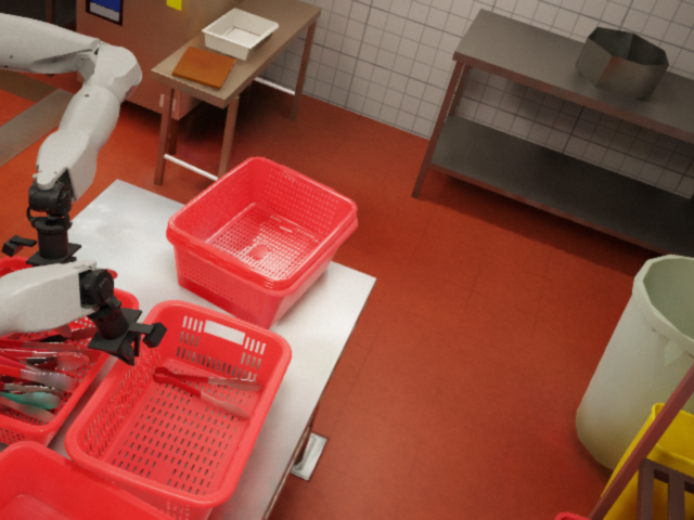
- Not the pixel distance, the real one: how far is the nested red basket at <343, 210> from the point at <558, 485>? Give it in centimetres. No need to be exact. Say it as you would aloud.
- one hundred forty centimetres
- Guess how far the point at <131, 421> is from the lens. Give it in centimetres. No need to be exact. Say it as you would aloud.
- one hundred sixty-nine centimetres
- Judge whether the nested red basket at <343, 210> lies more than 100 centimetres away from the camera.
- yes
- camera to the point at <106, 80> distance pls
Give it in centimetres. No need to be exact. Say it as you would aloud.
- one hundred seventy-six centimetres
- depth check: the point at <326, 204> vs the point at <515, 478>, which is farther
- the point at <515, 478>
